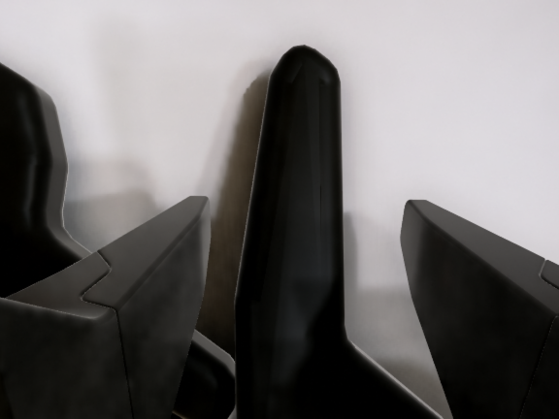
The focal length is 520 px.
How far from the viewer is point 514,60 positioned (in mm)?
139

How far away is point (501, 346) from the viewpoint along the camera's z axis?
0.072 meters

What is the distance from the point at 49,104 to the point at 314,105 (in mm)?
65

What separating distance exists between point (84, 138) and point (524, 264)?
10.9cm

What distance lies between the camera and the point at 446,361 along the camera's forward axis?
0.089 metres

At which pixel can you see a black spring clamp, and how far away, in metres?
[281,329], 0.104 metres

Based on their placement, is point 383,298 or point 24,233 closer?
point 24,233

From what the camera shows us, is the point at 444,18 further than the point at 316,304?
Yes

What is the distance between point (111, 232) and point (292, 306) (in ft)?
0.187

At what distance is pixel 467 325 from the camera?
82mm

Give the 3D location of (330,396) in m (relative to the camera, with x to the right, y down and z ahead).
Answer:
(0.010, 0.037, 0.102)

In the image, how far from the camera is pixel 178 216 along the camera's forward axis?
0.306 ft

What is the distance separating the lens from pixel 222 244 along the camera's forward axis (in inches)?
5.32

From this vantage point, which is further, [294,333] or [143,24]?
[143,24]

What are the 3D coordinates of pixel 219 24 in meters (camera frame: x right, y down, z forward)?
(-0.016, -0.050, 0.138)

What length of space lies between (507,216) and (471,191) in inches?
0.45

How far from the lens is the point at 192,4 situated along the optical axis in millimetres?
138

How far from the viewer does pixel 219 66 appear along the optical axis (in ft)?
0.452
